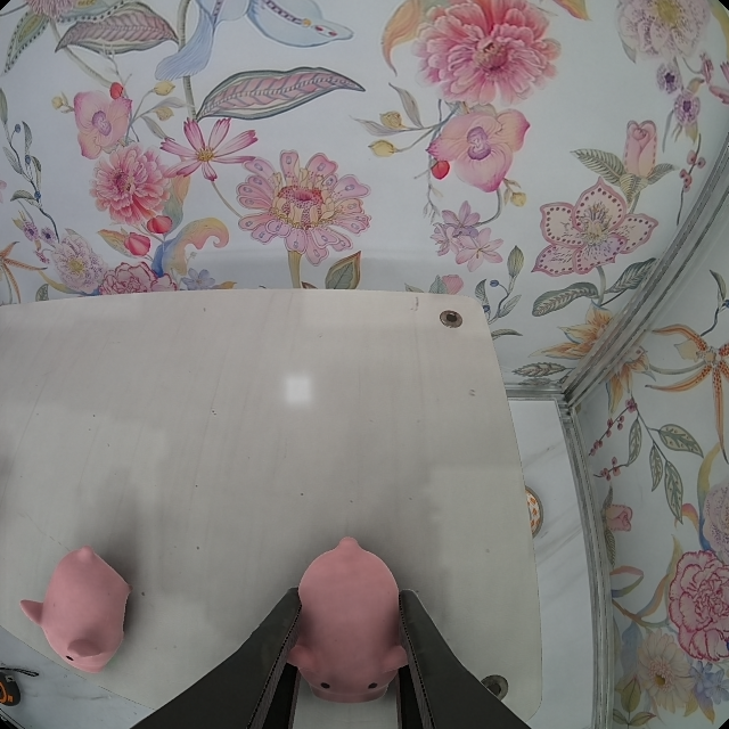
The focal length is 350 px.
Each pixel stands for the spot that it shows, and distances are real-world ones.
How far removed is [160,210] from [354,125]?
0.249 metres

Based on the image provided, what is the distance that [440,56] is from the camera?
0.215 m

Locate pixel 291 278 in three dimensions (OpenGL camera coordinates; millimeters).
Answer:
(-96, 112, -440)

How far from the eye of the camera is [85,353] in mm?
148

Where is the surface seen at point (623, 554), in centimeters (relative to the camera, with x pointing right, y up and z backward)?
(41.0, -30.0, -38.9)

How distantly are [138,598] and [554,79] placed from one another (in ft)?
1.461

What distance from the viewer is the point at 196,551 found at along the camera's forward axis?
0.099m

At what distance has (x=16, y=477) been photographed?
10.2 cm

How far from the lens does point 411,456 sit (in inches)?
4.95

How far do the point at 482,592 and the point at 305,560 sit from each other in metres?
0.060

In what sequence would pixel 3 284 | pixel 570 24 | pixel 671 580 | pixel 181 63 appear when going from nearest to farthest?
pixel 570 24, pixel 181 63, pixel 671 580, pixel 3 284

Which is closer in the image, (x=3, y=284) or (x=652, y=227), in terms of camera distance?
(x=652, y=227)

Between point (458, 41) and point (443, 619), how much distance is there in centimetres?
37.9

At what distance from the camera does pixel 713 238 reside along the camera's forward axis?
0.261 meters

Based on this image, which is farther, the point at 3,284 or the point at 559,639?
the point at 3,284

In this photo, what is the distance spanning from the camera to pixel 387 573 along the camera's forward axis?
8.1cm

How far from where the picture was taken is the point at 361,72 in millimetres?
234
